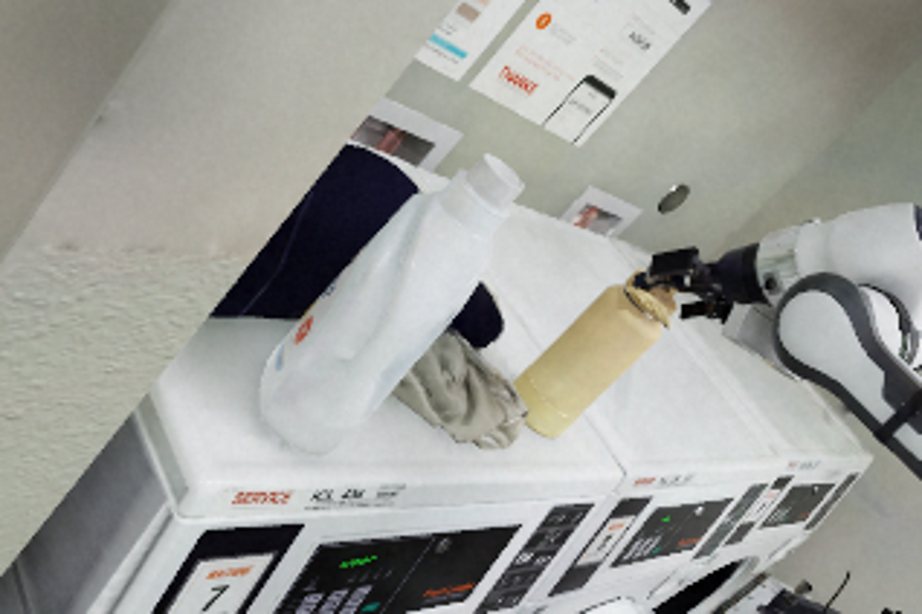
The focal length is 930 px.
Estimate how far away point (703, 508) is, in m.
1.618
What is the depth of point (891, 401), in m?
0.801
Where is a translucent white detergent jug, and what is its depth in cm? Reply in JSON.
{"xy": [445, 259], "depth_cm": 77.7}
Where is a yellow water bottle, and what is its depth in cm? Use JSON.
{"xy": [592, 331], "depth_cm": 113.5}
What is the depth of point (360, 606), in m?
1.009
